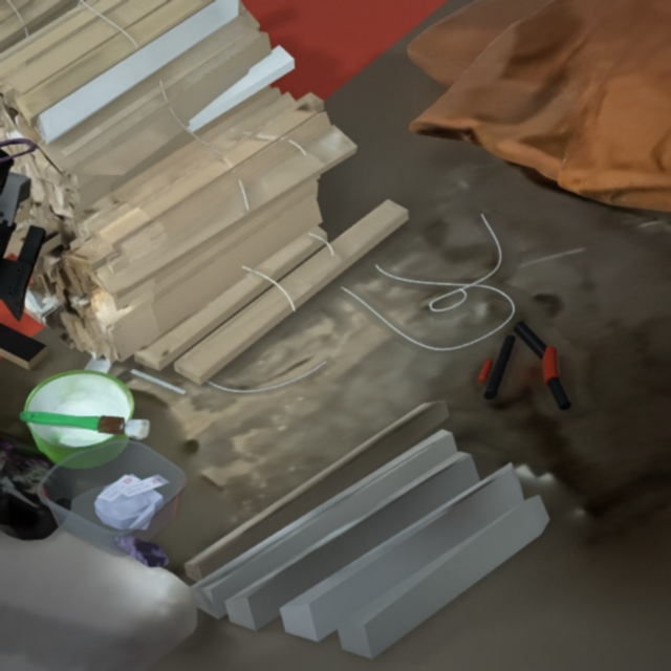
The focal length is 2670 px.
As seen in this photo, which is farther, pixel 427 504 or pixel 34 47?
pixel 34 47

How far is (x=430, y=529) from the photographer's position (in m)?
3.314

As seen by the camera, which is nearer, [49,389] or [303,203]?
[49,389]

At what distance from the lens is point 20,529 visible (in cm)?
338.5

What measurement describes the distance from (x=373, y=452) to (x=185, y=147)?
1.770 ft

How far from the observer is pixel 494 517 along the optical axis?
11.084 feet

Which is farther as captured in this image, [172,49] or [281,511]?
[172,49]

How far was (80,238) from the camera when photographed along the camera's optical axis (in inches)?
141.99

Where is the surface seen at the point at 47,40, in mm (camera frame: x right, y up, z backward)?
(-391, 401, -3628)

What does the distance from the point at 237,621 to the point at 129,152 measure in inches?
27.35

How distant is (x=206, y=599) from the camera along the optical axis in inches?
129.20

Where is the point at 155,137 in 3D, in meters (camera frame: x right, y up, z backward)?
(-0.244, 0.269, -3.628)

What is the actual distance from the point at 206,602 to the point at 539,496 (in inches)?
17.44

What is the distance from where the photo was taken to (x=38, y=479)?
3.422 meters

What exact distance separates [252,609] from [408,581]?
0.635 feet

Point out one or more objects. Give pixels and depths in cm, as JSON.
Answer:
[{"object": "clear plastic tub", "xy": [105, 466], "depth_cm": 344.7}, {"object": "grey slat", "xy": [360, 629], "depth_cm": 321.2}, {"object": "green handled brush", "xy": [116, 426], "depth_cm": 343.1}]

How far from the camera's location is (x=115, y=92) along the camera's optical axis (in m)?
3.584

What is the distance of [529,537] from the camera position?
3.361m
